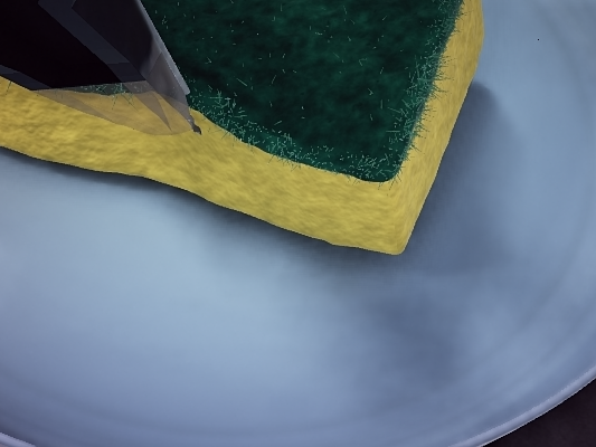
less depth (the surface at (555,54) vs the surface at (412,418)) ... the surface at (412,418)
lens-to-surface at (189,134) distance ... 0.296 metres
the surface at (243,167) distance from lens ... 0.293 metres
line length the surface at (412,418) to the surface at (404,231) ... 0.036 metres
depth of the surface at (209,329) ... 0.294 metres
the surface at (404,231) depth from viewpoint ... 0.294 metres
